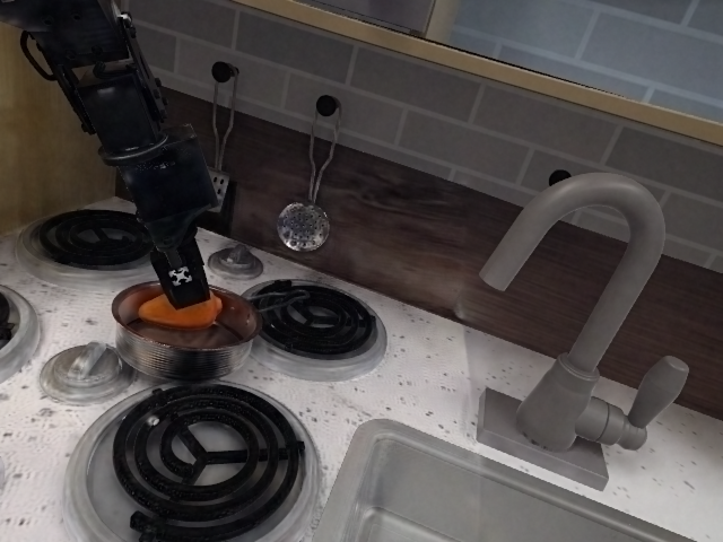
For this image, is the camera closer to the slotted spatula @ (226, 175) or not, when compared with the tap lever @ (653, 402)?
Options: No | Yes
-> No
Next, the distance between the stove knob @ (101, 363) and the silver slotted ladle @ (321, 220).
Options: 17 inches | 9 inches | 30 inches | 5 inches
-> 9 inches
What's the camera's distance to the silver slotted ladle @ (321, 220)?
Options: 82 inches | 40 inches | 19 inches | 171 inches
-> 19 inches
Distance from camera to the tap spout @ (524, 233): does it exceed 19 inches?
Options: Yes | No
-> No
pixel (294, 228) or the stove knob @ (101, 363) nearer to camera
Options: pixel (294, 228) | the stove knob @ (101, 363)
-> the stove knob @ (101, 363)
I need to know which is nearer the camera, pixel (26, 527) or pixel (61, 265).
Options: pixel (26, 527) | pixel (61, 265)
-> pixel (26, 527)
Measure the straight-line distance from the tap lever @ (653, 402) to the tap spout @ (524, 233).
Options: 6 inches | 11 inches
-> 6 inches
